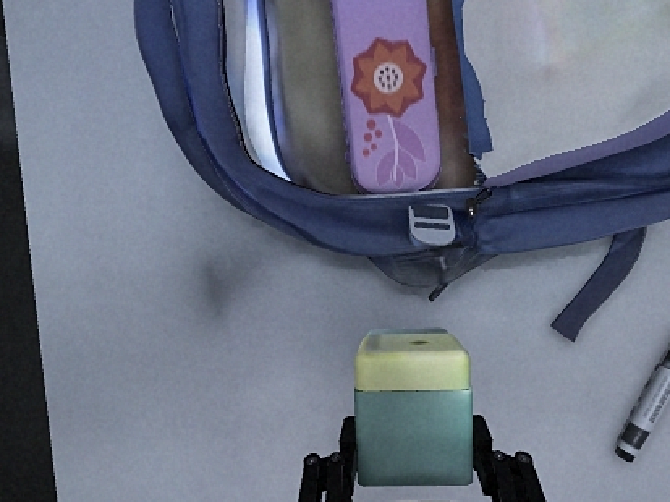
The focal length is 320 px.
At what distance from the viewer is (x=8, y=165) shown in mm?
1312

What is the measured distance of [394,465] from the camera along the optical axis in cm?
13.7

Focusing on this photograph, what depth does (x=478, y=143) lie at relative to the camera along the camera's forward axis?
0.231 meters

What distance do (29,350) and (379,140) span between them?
4.950 feet

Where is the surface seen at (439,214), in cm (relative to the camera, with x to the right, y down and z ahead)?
(8.2, -2.6, 23.7)

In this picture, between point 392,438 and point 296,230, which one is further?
point 296,230

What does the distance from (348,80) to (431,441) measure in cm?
27.4

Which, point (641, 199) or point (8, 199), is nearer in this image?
point (641, 199)

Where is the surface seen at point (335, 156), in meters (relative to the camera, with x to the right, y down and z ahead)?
(0.008, -0.086, 0.323)

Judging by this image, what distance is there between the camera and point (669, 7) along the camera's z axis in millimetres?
180

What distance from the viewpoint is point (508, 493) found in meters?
0.102

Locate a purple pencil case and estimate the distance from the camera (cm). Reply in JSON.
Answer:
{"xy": [374, 0], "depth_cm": 28.6}

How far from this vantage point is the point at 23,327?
50.62 inches

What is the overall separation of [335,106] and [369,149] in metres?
0.073

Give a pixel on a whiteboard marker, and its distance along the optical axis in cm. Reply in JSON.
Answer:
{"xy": [649, 402], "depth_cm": 24.6}

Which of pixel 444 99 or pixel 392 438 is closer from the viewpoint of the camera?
pixel 392 438

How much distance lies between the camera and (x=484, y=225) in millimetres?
230

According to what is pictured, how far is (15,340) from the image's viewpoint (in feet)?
4.232

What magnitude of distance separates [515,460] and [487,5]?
0.961ft
